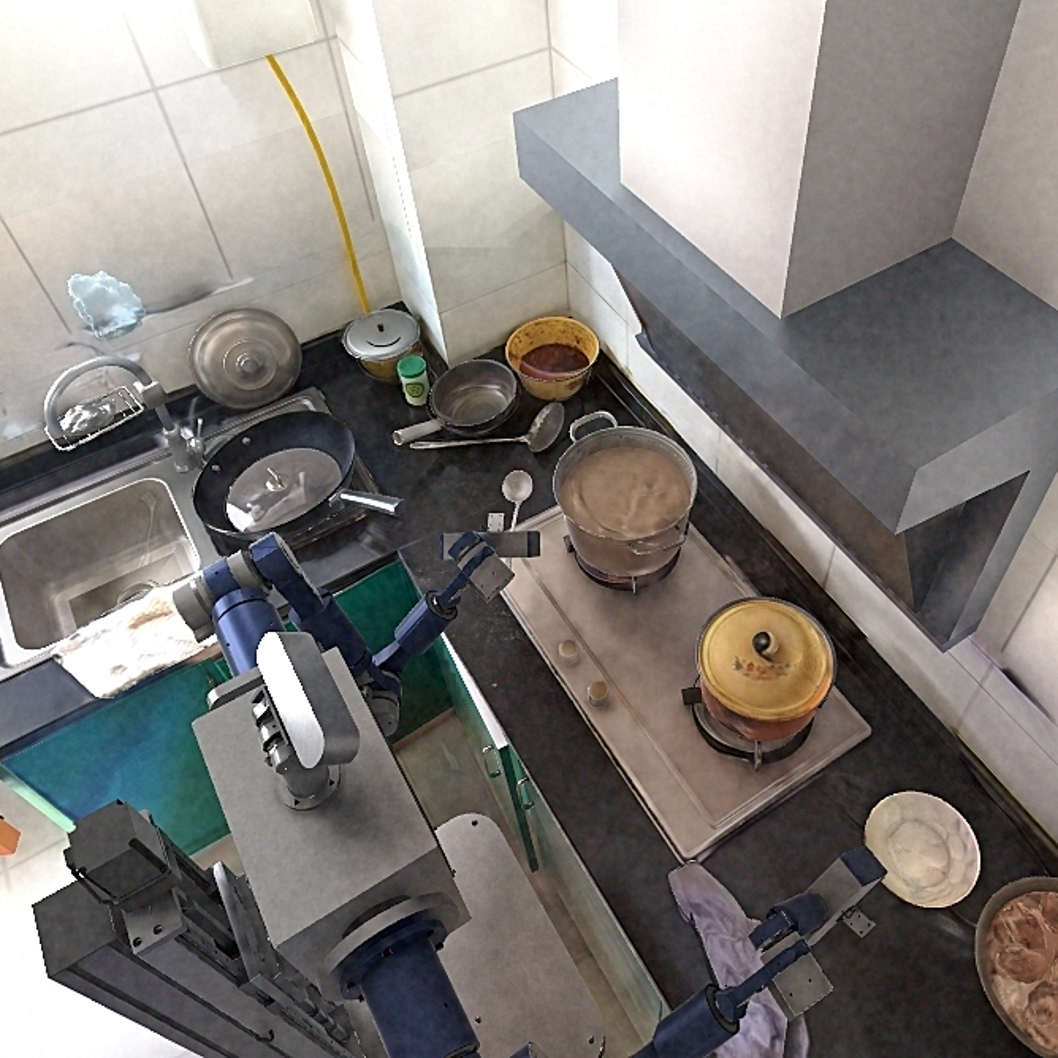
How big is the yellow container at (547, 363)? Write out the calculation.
Actual size: about 20.1 cm
Edge pixels: (510, 338), (590, 373)
Apparent size = sqrt((590 - 510)^2 + (373 - 338)^2) = 87 px
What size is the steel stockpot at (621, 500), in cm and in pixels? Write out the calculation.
Actual size: about 27.7 cm
Edge pixels: (597, 569), (647, 429)
Apparent size = sqrt((647 - 597)^2 + (569 - 429)^2) = 149 px
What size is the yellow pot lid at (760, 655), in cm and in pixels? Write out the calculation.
Actual size: about 20.7 cm
Edge pixels: (719, 614), (812, 707)
Apparent size = sqrt((812 - 719)^2 + (707 - 614)^2) = 132 px
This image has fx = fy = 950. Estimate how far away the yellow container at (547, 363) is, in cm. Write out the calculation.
Depth = focal length * actual size / apparent size = 950 * 20.1 / 87 = 219.5 cm
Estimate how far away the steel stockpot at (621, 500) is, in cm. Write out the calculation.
Depth = focal length * actual size / apparent size = 950 * 27.7 / 149 = 176.6 cm
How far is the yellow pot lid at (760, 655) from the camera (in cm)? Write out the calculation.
Depth = focal length * actual size / apparent size = 950 * 20.7 / 132 = 149.0 cm
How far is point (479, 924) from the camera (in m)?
1.794
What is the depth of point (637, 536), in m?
1.655
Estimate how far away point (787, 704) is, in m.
1.438
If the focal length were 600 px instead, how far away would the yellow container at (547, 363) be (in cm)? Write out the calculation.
Depth = focal length * actual size / apparent size = 600 * 20.1 / 87 = 138.6 cm
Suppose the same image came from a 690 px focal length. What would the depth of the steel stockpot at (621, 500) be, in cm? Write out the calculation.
Depth = focal length * actual size / apparent size = 690 * 27.7 / 149 = 128.3 cm
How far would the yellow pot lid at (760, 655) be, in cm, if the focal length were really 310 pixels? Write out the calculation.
Depth = focal length * actual size / apparent size = 310 * 20.7 / 132 = 48.6 cm
